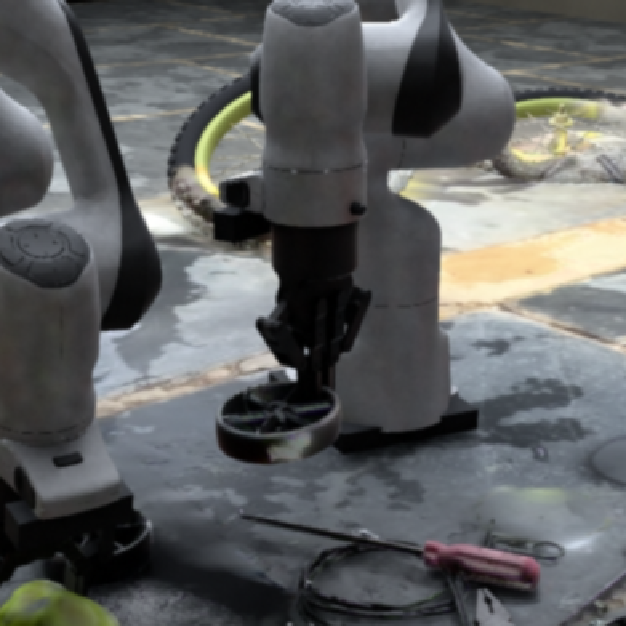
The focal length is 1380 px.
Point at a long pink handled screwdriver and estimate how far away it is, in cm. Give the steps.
Location: (516, 570)
Edges: (240, 516), (539, 576)
Span in the image = √((539 − 240)² + (576 − 516)²) = 305 px
Actual span ≈ 29.0 cm
Distance from the camera = focal length × actual span / span in the image = 1380 × 29.0 / 305 = 131.2 cm
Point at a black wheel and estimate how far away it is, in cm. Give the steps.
Location: (255, 421)
Edges: (216, 422), (341, 422)
Span in the image = 341 − 216 = 125 px
Actual span ≈ 10.7 cm
Distance from the camera = focal length × actual span / span in the image = 1380 × 10.7 / 125 = 118.1 cm
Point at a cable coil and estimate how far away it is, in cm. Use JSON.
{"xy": [468, 623], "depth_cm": 117.1}
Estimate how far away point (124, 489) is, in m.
1.015
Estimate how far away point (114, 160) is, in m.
1.060
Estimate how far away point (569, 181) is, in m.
2.732
